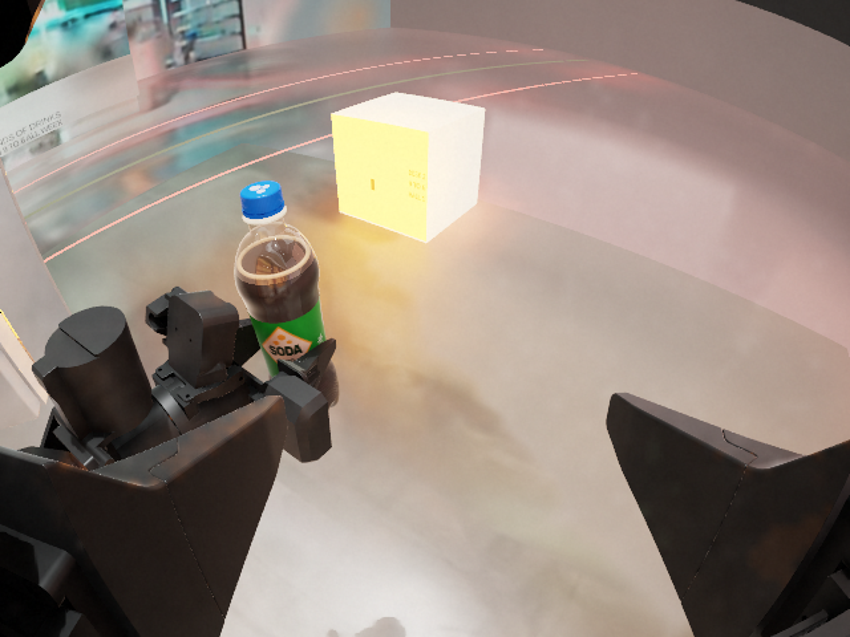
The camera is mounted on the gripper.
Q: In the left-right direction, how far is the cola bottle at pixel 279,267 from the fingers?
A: 0.105 metres left
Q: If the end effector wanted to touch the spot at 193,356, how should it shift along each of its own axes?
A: 0.160 metres left / 0.046 metres down / 0.151 metres forward
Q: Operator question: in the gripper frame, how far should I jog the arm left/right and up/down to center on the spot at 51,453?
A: 0.251 metres left / 0.088 metres down
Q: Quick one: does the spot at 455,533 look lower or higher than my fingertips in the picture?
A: lower
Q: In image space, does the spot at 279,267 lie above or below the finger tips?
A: above
